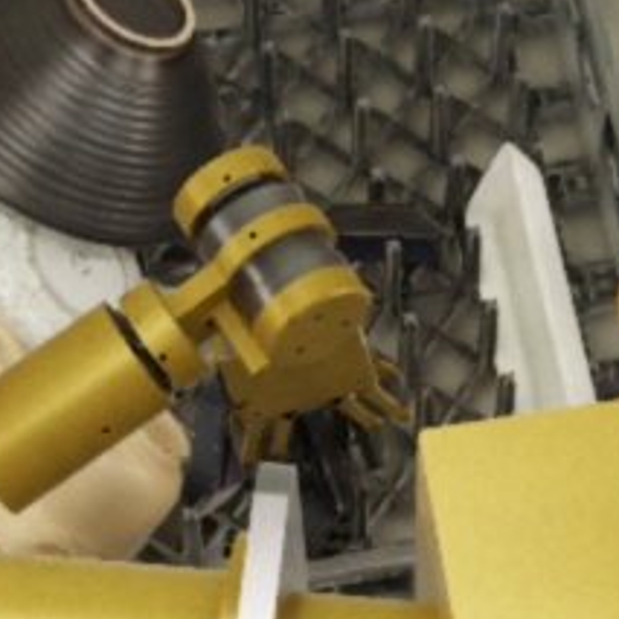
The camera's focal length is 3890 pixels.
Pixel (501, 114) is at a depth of 259 cm.
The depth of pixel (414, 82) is 259 cm.
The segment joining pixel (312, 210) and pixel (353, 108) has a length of 47 cm.
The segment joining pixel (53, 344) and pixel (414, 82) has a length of 61 cm.
